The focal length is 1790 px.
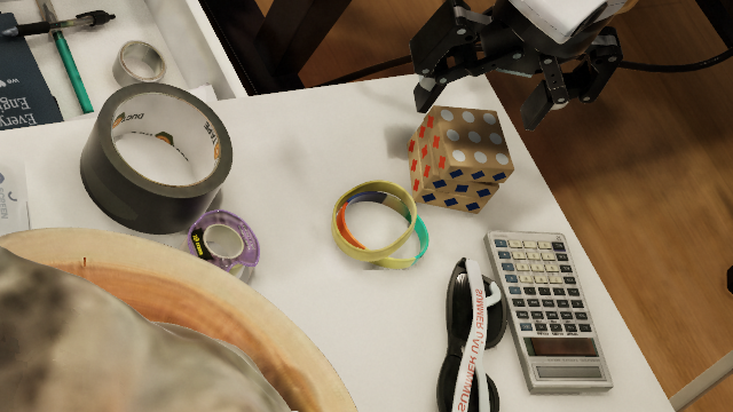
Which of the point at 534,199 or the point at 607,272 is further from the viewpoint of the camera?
the point at 607,272

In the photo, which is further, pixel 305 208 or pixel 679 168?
pixel 679 168

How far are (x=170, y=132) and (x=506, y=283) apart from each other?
0.901 ft

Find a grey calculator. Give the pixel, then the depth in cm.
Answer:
(530, 280), 134.4 cm

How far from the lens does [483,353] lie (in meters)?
1.300

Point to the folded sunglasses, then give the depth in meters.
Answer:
(459, 382), 1.239 meters

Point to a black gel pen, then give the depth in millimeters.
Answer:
(33, 30), 1587 millimeters

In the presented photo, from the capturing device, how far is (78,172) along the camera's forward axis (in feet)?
4.069

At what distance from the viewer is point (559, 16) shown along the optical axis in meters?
1.147

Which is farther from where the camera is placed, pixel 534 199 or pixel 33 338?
pixel 534 199

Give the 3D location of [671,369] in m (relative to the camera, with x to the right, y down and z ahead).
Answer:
(0.414, 0.221, 2.425)

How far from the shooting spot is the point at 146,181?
119.7 centimetres

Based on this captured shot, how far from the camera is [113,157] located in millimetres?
1198

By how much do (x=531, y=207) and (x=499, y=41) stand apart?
18.9 centimetres

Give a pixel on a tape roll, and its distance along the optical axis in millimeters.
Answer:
[158,64], 1650 millimeters

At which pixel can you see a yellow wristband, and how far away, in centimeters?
(369, 187), 132.7 centimeters

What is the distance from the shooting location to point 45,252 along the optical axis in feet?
3.653

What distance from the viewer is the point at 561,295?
135.0cm

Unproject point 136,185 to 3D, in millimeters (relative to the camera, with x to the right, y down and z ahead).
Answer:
(-153, -13, 1193)

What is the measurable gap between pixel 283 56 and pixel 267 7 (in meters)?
0.330

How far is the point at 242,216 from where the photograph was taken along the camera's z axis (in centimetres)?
127.8

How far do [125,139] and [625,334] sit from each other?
0.409 meters

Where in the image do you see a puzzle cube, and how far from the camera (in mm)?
(455, 151), 1323 mm
